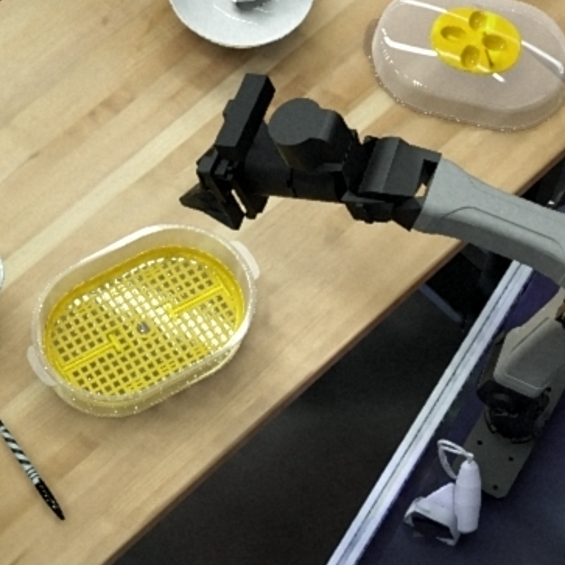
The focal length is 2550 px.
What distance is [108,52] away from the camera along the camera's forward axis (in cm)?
300.3

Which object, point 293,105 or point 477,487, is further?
point 477,487

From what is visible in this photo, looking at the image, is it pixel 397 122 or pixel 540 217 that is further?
pixel 397 122

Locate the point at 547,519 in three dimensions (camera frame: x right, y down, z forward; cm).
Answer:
(30.2, 27.0, 290.3)

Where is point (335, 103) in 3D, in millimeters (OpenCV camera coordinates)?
(62, -210, 2994)

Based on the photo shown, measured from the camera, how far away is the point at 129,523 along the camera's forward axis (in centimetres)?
275.4

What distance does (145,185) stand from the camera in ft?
9.62

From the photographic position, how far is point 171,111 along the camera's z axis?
297.5cm

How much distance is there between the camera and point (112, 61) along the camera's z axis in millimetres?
2998

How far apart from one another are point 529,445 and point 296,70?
20.45 inches

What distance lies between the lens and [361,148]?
2553 mm

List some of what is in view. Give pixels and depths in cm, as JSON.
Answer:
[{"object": "clear oval dome", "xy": [522, 86], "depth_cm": 297.0}, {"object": "yellow strainer insert", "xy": [229, 294], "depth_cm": 285.8}]

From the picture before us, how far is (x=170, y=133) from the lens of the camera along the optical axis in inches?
116.63

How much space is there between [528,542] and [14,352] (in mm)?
618

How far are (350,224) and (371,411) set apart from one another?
0.95 meters

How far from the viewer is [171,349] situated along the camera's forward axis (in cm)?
282.4

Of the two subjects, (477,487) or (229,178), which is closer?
(229,178)

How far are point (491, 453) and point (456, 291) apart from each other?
93.3 cm
